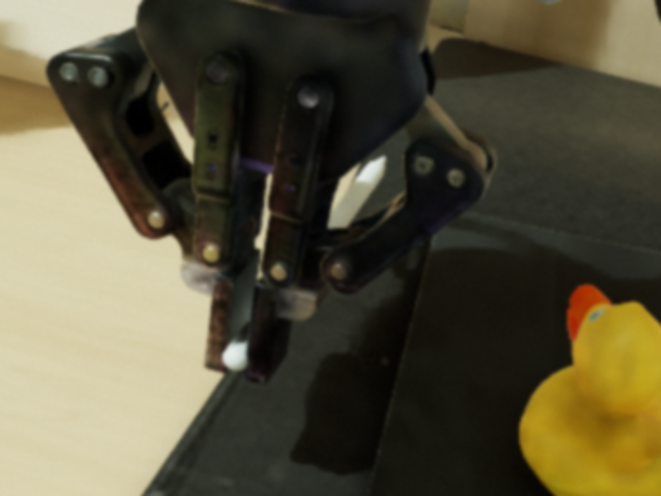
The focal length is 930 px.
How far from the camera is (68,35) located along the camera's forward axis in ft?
2.127

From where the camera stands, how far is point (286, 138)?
26.4 cm

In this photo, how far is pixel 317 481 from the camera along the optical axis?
0.342 metres

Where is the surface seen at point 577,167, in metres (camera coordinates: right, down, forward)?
(0.152, -0.049, 0.554)

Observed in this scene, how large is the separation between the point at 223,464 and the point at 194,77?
0.145 metres

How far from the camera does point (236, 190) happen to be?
0.281 meters

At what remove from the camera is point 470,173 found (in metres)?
0.255

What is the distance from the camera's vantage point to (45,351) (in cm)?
40.0

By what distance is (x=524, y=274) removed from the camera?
449mm

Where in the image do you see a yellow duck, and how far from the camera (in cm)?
[610,393], 30.4 cm

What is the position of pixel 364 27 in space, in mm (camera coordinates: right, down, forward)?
(10, -58, 250)

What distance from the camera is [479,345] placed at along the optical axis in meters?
0.397
